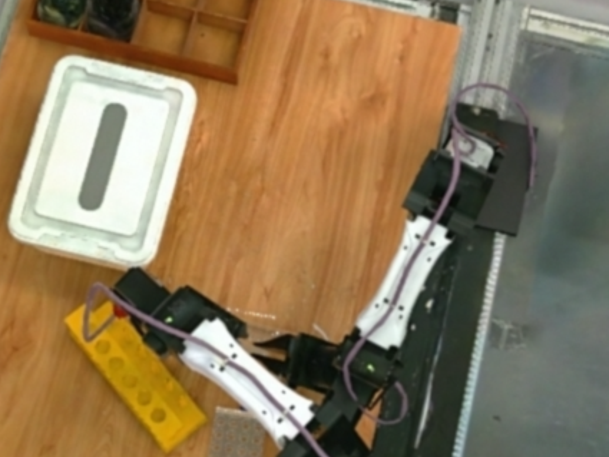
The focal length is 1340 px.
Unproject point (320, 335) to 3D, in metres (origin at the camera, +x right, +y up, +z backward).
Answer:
(0.024, -0.163, -2.035)

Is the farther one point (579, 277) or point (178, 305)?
point (579, 277)

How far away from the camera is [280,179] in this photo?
2.103 m

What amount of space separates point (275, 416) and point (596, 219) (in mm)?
772

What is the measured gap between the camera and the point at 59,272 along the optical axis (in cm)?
204.3

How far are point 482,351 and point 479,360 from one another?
0.56 inches

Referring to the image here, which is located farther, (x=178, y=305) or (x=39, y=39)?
(x=39, y=39)

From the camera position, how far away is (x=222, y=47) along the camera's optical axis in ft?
7.077

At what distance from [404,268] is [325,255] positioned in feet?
1.272

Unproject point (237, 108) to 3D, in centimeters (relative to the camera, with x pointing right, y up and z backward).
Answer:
(-10.7, 19.1, -213.3)

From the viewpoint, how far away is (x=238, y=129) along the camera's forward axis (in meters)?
2.123

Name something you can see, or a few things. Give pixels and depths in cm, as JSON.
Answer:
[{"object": "white lidded storage box", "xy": [102, 149], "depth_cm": 193.5}, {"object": "clear plastic test tube rack", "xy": [245, 419], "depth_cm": 195.8}]

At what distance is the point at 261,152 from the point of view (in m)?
2.114

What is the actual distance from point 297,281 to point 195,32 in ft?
1.451

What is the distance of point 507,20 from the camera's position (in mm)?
2202

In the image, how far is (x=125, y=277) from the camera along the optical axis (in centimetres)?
169.3

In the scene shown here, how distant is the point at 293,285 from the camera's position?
6.743ft
